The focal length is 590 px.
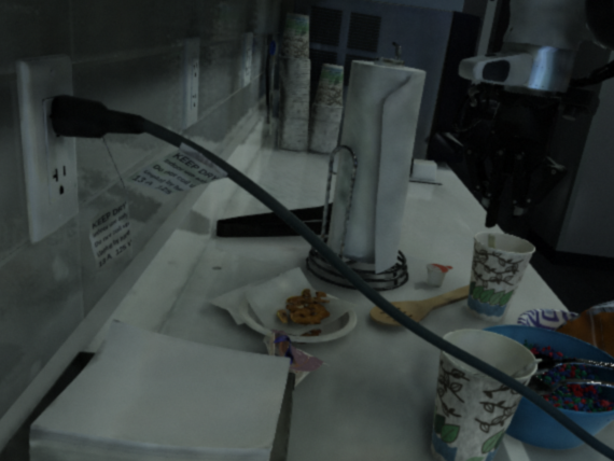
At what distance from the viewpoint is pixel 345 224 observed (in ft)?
2.83

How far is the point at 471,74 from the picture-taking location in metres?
0.69

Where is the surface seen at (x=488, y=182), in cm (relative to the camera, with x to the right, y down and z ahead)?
(24.8, -6.2, 78.5)

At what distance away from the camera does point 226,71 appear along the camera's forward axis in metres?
1.14

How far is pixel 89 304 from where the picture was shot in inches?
20.82

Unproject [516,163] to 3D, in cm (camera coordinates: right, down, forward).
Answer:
(26.6, -8.2, 73.1)

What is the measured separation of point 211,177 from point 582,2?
1.605 ft

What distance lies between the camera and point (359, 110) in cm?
84.1

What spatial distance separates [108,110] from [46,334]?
16.9 centimetres

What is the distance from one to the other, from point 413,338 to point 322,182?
779mm

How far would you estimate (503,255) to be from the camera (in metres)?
0.79

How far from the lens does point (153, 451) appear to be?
32.5 centimetres

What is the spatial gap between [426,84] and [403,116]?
103.7 centimetres

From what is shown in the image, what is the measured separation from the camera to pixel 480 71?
0.69 metres

